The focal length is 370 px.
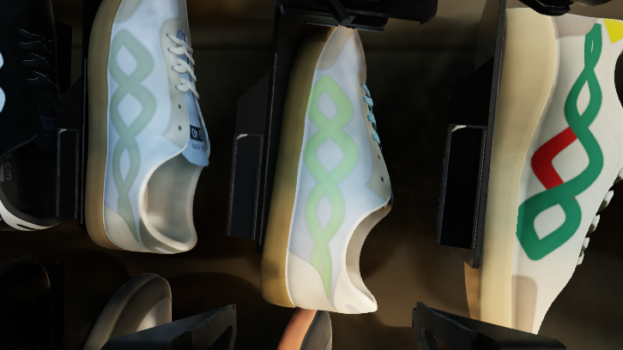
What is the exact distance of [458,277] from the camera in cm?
36.5

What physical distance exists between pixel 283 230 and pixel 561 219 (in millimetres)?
178

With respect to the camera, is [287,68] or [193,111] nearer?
[287,68]

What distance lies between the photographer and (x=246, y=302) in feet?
1.400

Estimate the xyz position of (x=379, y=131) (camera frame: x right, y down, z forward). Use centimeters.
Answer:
(6.9, -4.4, 37.6)

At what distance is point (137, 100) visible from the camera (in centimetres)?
29.9

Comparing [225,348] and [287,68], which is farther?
[287,68]

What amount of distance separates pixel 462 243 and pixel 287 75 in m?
0.172

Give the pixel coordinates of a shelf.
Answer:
(464, 196)

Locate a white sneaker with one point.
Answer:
(333, 184)

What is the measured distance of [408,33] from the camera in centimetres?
36.3

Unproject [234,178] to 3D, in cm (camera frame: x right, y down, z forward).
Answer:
(-5.6, 0.3, 27.2)

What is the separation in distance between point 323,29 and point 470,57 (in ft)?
0.481

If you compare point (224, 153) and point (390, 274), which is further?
point (224, 153)

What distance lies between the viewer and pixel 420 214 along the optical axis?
371 millimetres

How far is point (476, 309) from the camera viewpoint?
0.795 ft

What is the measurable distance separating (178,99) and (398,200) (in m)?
0.227

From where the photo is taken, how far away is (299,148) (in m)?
0.274

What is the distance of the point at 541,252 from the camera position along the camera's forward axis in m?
0.229
